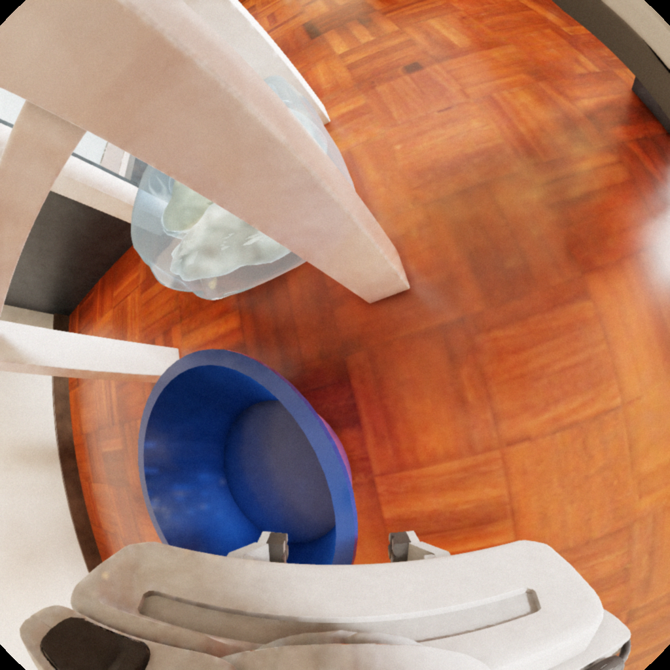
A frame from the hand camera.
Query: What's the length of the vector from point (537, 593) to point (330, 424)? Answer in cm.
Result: 25.9 cm.
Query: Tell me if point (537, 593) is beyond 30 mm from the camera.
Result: Yes.
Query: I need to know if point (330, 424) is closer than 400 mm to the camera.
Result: Yes.
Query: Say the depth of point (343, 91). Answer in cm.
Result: 37.7 cm.
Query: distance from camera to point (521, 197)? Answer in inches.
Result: 10.2 in.
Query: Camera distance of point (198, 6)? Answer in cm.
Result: 16.7 cm.
